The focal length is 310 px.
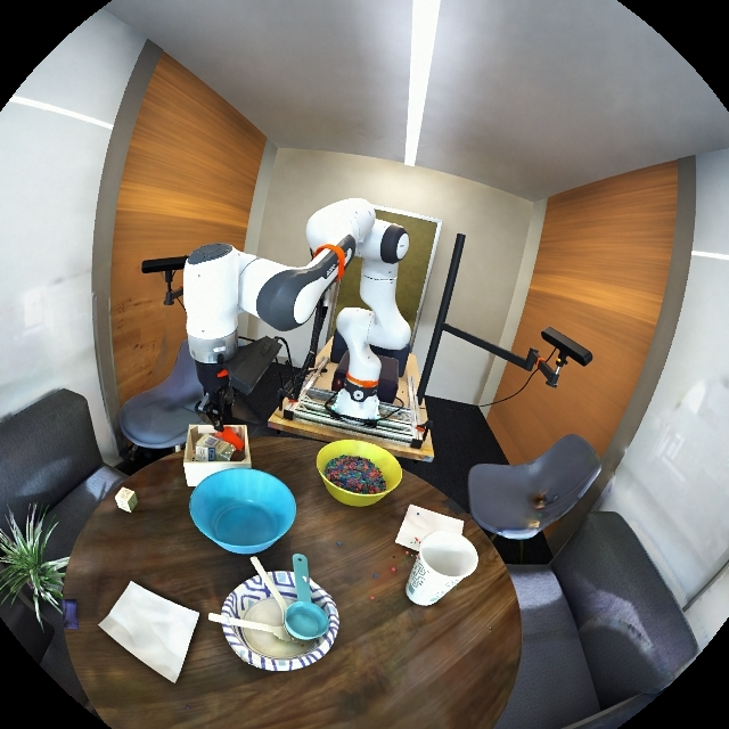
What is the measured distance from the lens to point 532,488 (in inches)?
63.64

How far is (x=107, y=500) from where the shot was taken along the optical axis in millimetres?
385

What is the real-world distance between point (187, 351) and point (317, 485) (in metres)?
1.725

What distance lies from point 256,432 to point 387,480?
2.050 meters

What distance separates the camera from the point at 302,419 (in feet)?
3.496

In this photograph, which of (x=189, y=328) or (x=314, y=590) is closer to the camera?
(x=314, y=590)

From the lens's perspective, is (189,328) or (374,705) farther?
(189,328)

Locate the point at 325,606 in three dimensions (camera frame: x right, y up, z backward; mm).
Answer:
(-54, -330, -323)

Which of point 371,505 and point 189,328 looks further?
point 371,505

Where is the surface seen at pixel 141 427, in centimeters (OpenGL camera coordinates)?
(-142.3, -40.4, -156.4)

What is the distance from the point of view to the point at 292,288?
0.421 m

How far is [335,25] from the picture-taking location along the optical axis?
32.68 inches

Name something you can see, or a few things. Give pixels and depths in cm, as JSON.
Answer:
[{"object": "yellow bowl", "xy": [340, 449], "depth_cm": 66.0}, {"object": "white napkin", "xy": [153, 615], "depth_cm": 24.2}, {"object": "chair", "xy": [494, 486], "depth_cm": 164.3}, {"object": "blue bowl", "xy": [255, 508], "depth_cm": 49.9}, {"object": "paper cup", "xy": [440, 564], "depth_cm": 41.3}, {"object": "teal measuring scoop", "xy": [308, 627], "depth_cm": 29.5}]

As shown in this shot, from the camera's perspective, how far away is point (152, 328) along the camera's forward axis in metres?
1.876

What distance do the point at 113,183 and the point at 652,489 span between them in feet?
10.928

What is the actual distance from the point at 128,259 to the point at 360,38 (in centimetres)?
186.5

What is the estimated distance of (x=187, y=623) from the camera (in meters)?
0.252

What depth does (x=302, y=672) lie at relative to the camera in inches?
9.44
